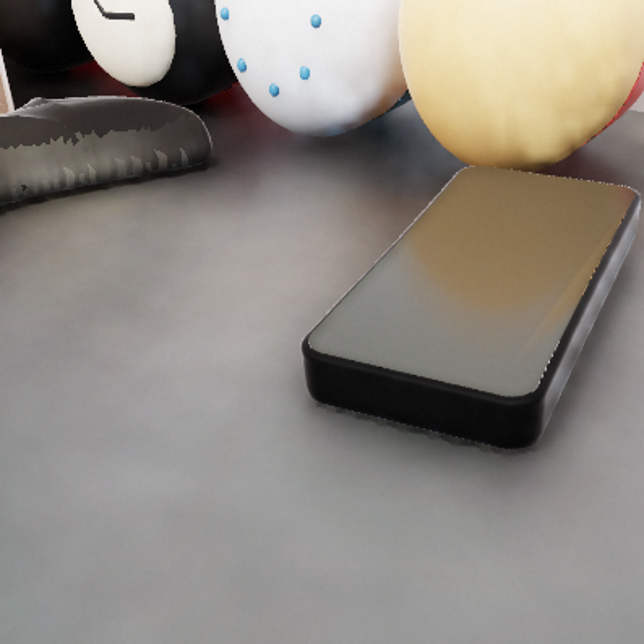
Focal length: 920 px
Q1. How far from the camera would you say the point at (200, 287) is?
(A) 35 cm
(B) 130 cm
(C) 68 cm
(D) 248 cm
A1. (A) 35 cm

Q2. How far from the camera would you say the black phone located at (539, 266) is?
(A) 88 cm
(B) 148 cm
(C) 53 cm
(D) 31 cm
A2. (D) 31 cm

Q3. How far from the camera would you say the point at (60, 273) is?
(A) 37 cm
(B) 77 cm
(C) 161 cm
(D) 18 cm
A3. (A) 37 cm

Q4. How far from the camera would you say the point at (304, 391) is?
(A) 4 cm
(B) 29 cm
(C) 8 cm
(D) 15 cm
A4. (B) 29 cm

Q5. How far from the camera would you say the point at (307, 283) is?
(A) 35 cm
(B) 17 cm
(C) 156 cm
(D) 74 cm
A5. (A) 35 cm

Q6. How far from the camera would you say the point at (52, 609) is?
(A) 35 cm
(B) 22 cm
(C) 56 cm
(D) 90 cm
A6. (B) 22 cm

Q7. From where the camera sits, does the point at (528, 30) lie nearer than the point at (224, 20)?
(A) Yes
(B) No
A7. (A) Yes

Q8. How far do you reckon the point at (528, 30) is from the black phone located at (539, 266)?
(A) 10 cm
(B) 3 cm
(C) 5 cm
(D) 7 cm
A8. (A) 10 cm

